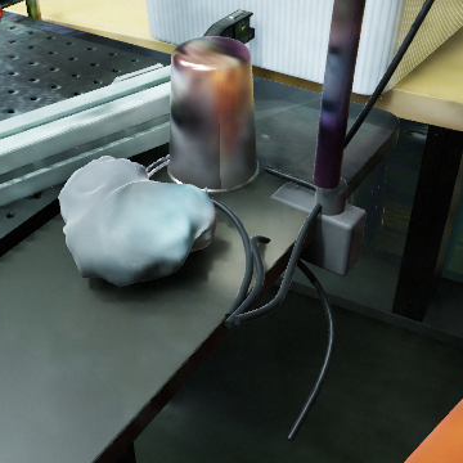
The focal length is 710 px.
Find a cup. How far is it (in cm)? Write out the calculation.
Location: (196, 112)
Endpoints: (213, 36), (213, 194)
Apparent span = 194 - 36 = 158 px
Physical span ≈ 10.5 cm
Depth = focal length · physical span / apparent span = 710 · 10.5 / 158 = 47.2 cm
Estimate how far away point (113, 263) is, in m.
0.391
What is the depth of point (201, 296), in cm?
41.0
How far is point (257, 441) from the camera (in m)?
1.233
